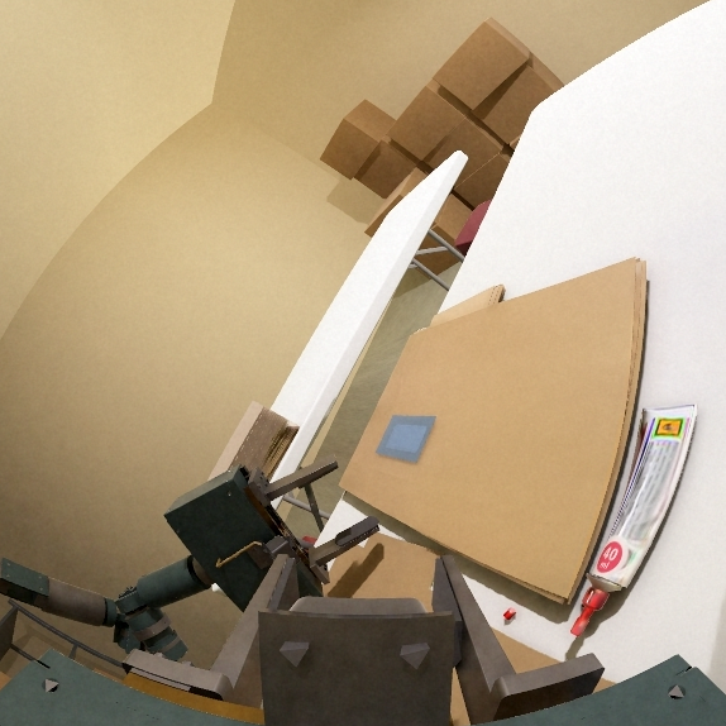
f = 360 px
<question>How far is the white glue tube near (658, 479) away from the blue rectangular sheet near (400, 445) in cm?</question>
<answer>27.8 centimeters</answer>
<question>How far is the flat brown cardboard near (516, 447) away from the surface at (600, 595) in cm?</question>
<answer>13.2 centimeters</answer>
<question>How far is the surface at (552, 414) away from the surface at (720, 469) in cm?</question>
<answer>12.9 centimeters</answer>
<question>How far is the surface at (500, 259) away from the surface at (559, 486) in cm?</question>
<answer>34.7 centimeters</answer>
